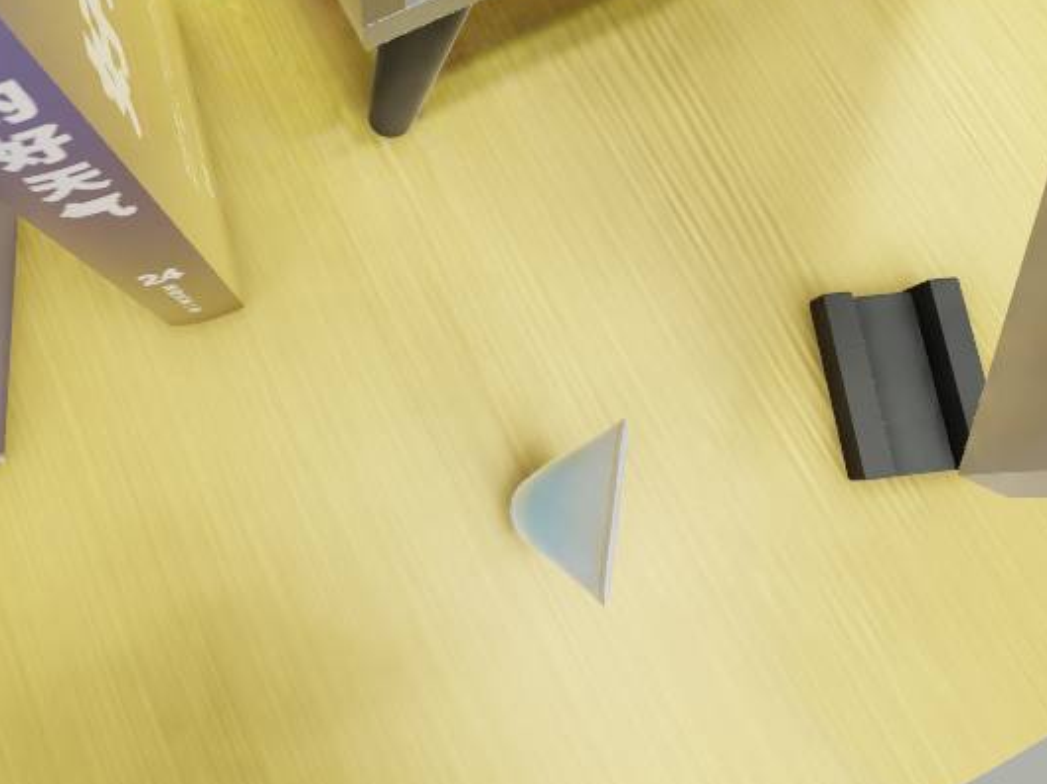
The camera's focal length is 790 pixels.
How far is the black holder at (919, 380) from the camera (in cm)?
35.4
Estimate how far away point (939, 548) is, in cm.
34.9
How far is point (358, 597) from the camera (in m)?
0.341
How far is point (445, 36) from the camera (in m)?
0.315
